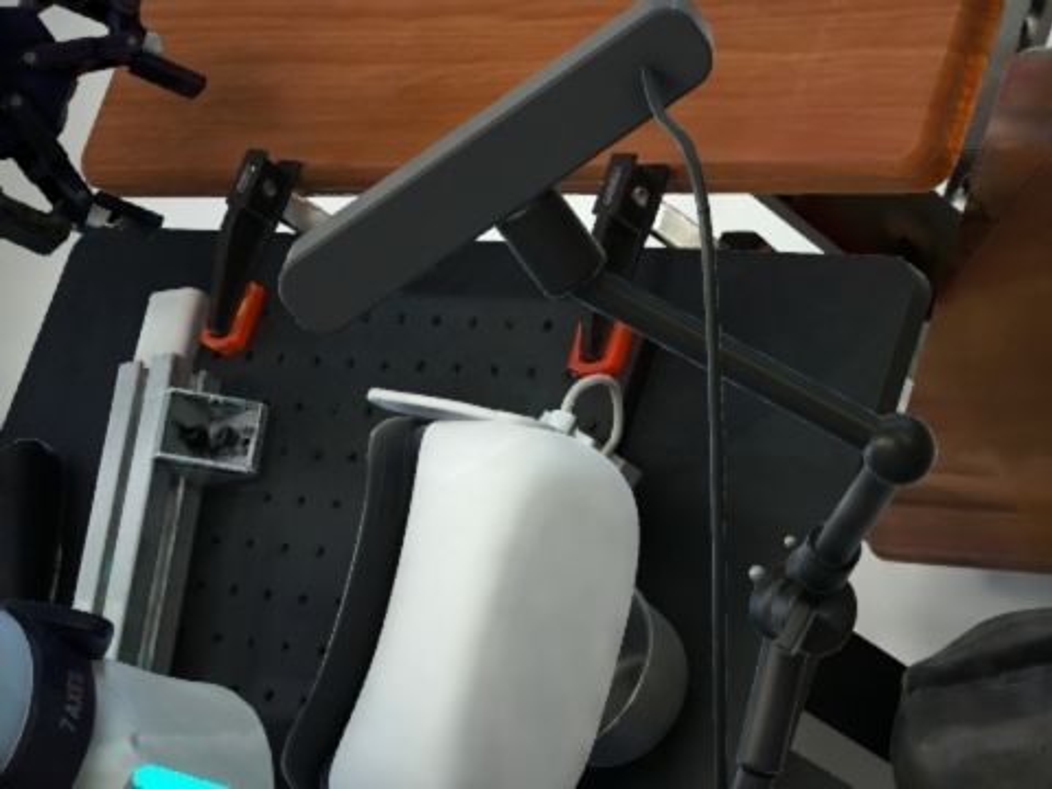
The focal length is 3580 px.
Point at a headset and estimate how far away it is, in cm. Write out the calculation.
Position in the image: (413, 689)
Edge pixels: (348, 574), (622, 640)
Apparent size = sqrt((622 - 348)^2 + (640 - 574)^2) = 282 px
Actual size ≈ 12.2 cm
Distance = focal length * actual size / apparent size = 3580 * 12.2 / 282 = 154.9 cm
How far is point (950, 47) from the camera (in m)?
1.655
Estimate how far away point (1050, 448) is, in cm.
242.5
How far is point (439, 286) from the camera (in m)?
1.827
